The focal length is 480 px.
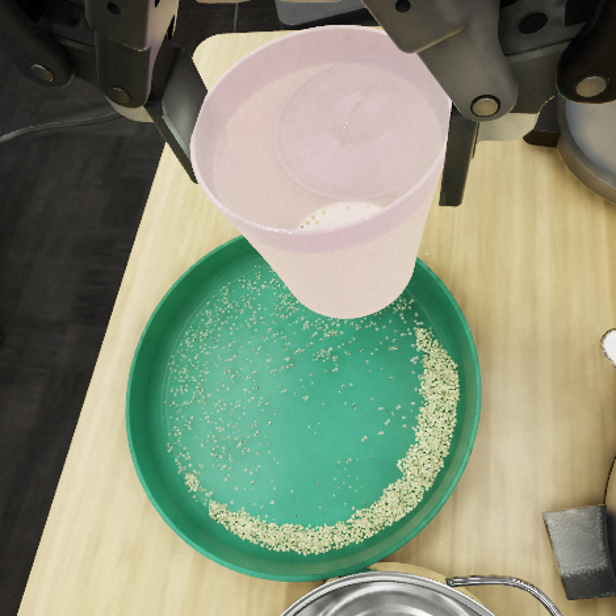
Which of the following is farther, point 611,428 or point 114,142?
point 114,142

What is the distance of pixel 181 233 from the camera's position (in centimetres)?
31.9

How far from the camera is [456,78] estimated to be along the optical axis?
0.09m

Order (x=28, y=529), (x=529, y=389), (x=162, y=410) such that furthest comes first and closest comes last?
(x=28, y=529) > (x=162, y=410) > (x=529, y=389)

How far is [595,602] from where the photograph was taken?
20.9cm

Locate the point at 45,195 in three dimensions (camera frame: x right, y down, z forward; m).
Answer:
(-0.796, -0.343, 1.444)

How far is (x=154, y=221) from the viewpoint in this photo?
1.072ft

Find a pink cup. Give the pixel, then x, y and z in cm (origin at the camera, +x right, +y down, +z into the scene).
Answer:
(322, 105), at (0.5, -7.3, 17.2)

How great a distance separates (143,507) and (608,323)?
266 mm

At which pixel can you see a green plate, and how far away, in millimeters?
[374,409], 252 millimeters

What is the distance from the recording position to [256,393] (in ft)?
0.88

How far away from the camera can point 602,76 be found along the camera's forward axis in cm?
8.5

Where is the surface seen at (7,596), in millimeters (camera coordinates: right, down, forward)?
(-654, 628, 1047)

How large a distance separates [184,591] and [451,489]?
14.3 centimetres

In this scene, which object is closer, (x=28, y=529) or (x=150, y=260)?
(x=150, y=260)

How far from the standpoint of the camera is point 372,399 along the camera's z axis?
25.4 cm

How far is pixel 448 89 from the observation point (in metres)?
0.10

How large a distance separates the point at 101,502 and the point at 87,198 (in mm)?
1333

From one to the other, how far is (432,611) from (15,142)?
1.80 meters
